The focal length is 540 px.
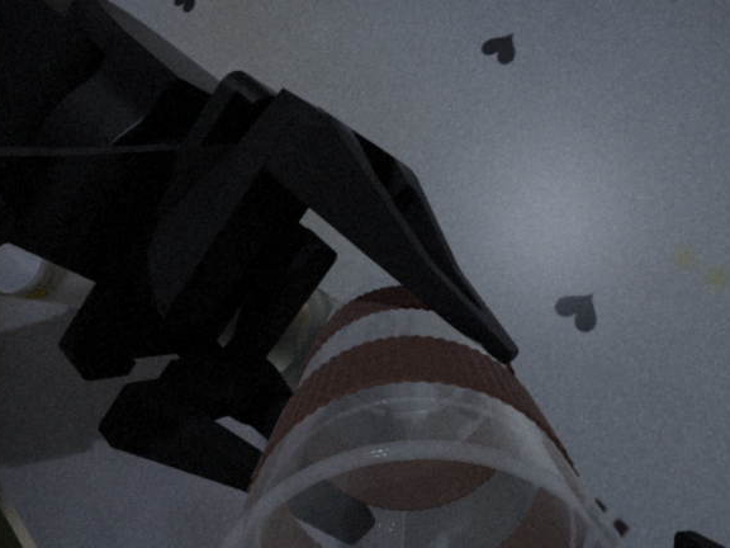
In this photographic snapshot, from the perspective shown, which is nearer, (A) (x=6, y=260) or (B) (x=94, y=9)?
(B) (x=94, y=9)

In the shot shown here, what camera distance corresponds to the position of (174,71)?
0.166m

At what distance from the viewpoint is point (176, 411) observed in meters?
0.155

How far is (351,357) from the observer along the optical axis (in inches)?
4.72

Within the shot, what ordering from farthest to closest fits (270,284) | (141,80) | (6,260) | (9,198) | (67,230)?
(6,260) → (270,284) → (141,80) → (67,230) → (9,198)

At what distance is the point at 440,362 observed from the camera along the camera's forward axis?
4.36 inches

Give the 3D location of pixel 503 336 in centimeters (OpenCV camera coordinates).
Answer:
(3.7, 1.7, 14.4)

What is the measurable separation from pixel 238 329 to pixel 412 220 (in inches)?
2.93

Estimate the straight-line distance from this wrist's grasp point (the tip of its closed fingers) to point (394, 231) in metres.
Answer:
0.075

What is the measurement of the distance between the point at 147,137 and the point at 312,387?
0.100 m

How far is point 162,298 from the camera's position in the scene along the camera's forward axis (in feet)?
0.491

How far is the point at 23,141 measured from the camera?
19.1 cm

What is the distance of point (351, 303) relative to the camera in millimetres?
171

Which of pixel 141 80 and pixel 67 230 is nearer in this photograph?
pixel 67 230

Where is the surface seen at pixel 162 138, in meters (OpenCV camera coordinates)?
(-0.062, -0.041, 0.170)

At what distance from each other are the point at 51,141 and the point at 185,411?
9.1 centimetres

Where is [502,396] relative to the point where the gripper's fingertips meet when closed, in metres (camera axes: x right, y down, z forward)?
(0.022, -0.030, 0.006)

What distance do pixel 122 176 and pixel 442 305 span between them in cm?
8.9

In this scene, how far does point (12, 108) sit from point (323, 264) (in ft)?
0.384

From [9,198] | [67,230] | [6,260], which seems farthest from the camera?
[6,260]

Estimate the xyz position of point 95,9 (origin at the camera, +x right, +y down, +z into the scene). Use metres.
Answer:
(-0.089, -0.087, 0.185)

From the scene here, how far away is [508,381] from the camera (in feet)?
0.379

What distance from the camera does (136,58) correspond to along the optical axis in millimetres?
166

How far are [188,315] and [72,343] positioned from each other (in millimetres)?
38

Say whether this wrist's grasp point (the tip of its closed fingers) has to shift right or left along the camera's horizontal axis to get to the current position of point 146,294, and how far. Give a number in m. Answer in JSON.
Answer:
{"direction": "left", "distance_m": 0.065}

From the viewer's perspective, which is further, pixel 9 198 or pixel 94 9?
pixel 94 9
